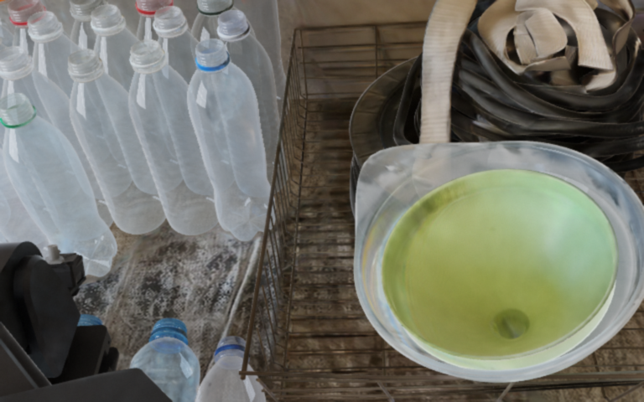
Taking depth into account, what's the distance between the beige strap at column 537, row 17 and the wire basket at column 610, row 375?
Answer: 11 inches.
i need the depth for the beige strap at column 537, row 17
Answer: 22 inches.
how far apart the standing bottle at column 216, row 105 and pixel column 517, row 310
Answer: 12 inches.
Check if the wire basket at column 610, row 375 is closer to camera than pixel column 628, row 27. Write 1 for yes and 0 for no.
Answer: 1
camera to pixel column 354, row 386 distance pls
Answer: 24 inches.
